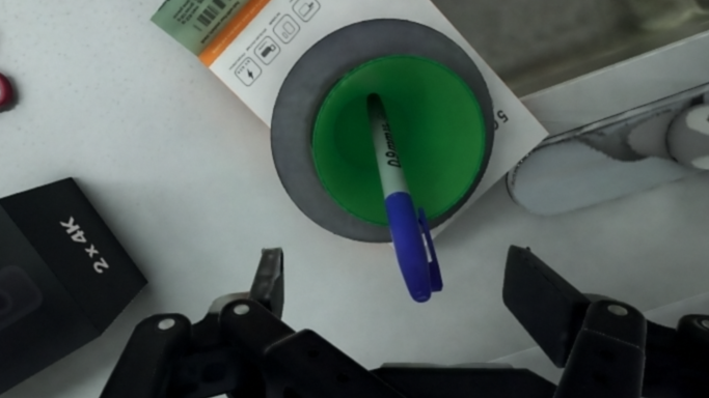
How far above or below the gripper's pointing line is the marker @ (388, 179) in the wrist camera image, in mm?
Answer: Up by 24 mm
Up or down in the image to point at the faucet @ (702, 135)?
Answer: Up
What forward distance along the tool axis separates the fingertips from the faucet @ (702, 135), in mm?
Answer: 108 mm
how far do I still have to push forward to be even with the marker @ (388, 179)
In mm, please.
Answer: 34 mm
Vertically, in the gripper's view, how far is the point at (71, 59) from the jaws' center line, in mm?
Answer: Up by 82 mm
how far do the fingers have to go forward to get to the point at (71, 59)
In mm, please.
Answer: 152 mm
